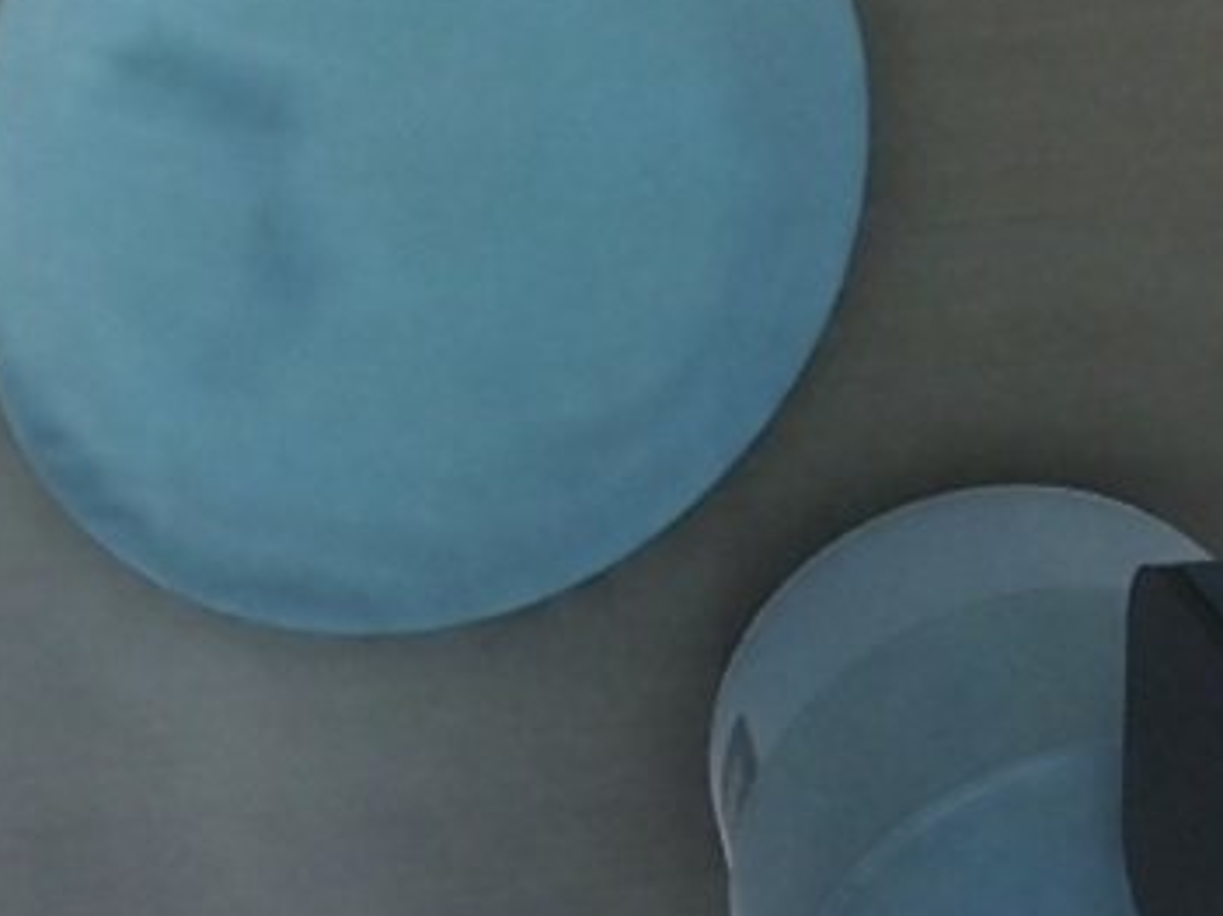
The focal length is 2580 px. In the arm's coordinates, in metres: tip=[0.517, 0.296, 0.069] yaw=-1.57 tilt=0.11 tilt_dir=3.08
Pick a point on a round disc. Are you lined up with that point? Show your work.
Round disc: pixel (524, 245)
Going straight down, the gripper lands at: (379, 300)
Offset right in the image ≈ 0.012 m
Offset up in the image ≈ 0.004 m
Image right, in the arm's axes = (cos(yaw), sin(yaw)) = (cos(-1.57), sin(-1.57)) = (0.001, -1.000)
Image up, in the arm's axes = (-sin(yaw), cos(yaw)) = (1.000, 0.001)
Move = offset right × image right + offset up × image up = 0.012 × (0.001, -1.000) + 0.004 × (1.000, 0.001) = (0.004, -0.012) m
New position = tip + move = (0.517, 0.296) + (0.004, -0.012) = (0.521, 0.284) m
Length of the move = √(0.004² + (-0.012)²) = 0.013 m
Lined up (within 0.02 m)? 0.013 < 0.02, so yes
